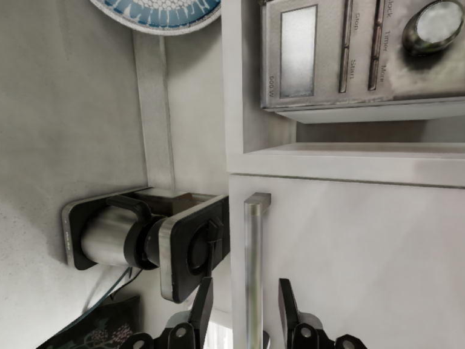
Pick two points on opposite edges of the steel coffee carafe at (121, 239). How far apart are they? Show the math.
Actual span ≈ 16.3 cm
Opposite edges: (117, 265), (129, 197)
Apparent span = √((129 - 117)² + (265 - 197)²) = 69 px
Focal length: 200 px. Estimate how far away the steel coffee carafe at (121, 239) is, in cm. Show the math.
Depth = focal length × actual span / apparent span = 200 × 16.3 / 69 = 47.2 cm
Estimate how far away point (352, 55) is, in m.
0.16
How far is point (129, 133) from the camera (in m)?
0.64
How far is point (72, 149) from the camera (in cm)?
50.1
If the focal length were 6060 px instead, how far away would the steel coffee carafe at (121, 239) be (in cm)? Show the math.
Depth = focal length × actual span / apparent span = 6060 × 16.3 / 69 = 1431.6 cm
